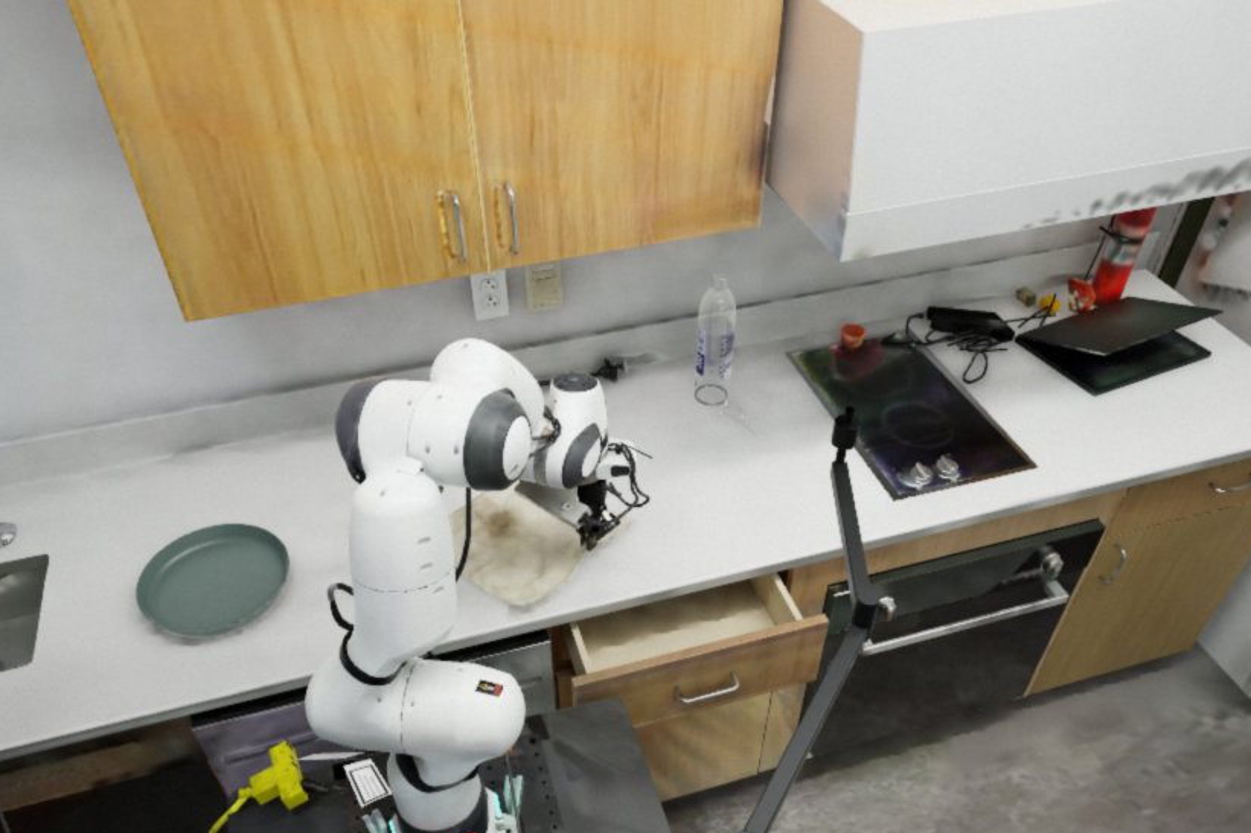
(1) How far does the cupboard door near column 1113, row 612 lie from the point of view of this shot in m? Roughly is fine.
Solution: 2.3
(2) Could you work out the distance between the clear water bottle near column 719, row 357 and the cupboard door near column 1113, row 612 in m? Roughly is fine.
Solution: 1.1
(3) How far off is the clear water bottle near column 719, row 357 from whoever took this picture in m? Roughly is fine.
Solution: 2.0
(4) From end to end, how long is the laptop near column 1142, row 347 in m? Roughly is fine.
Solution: 0.4
